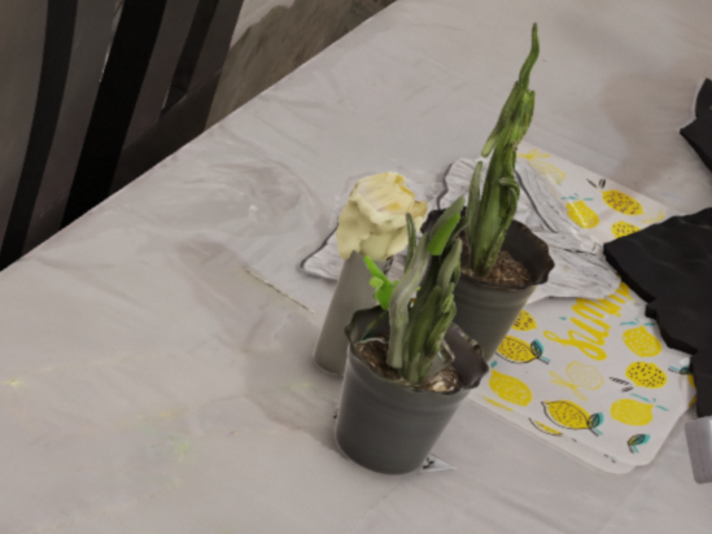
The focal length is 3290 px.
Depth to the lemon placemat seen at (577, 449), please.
about 2.77 m
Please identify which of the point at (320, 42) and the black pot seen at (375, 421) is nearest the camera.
the black pot seen at (375, 421)
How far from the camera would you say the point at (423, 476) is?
about 2.68 m
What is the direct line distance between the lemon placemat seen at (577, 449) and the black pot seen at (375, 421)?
about 0.22 m
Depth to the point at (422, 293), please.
about 2.62 m
